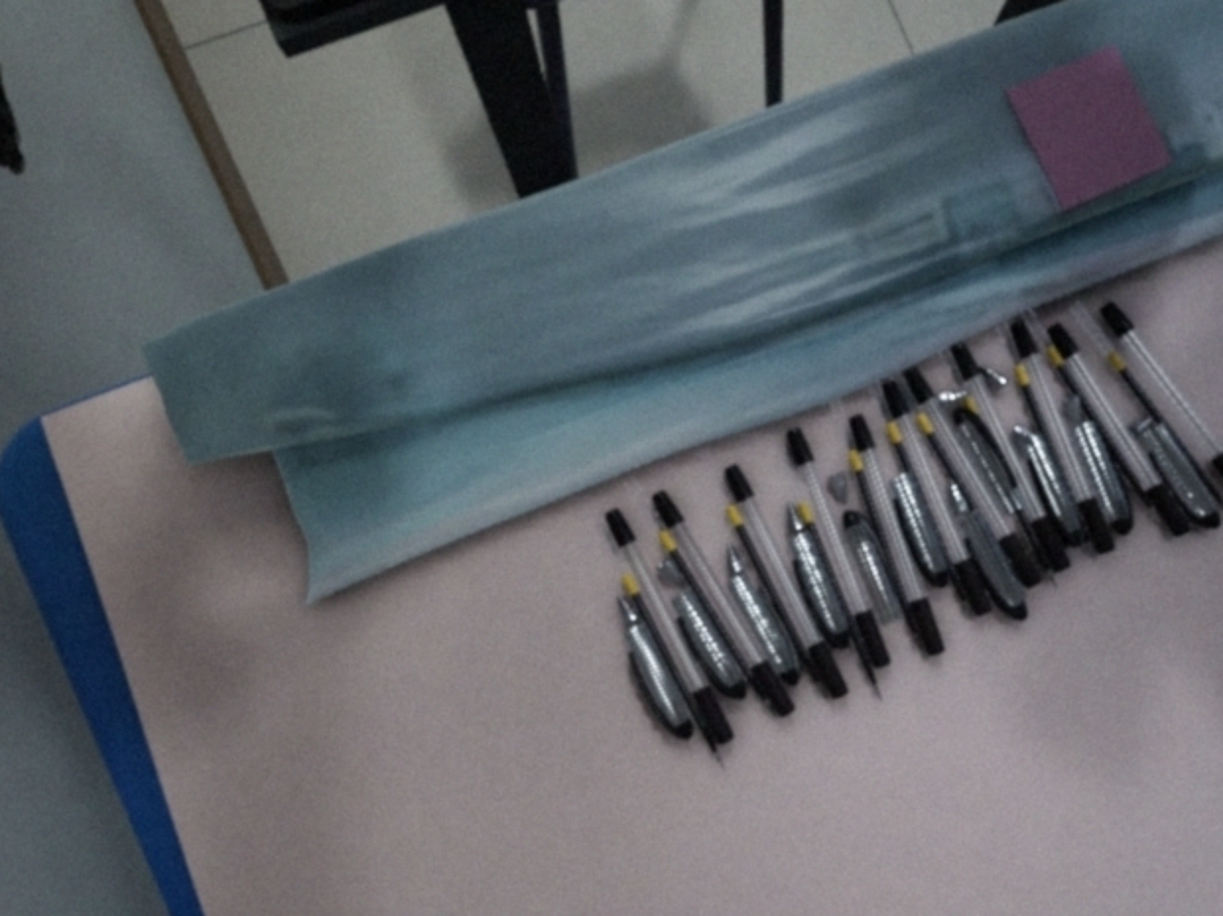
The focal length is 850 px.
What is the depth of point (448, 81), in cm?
119.8
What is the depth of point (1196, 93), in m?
0.413
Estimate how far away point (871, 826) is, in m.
0.417
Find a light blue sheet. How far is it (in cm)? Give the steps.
Position in the image: (414, 375)
Edges: (780, 102), (886, 376)
Apparent size = √((886 - 780)² + (376 - 102)²) = 294 px
True size ≈ 13.6 cm
Depth = focal length × true size / apparent size = 850 × 13.6 / 294 = 39.3 cm
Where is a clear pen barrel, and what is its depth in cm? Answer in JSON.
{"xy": [1194, 418], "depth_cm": 43.3}
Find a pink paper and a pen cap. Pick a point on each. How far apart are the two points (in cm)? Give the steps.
Pink paper: at (1068, 111), depth ≈ 40.5 cm
Pen cap: at (918, 534), depth ≈ 41.8 cm
Difference across the image ≈ 21.2 cm
Depth difference = 41.8 - 40.5 = 1.3 cm
Total distance = √(difference across the image² + depth difference²) = √(21.2² + 1.3²) = 21.2 cm
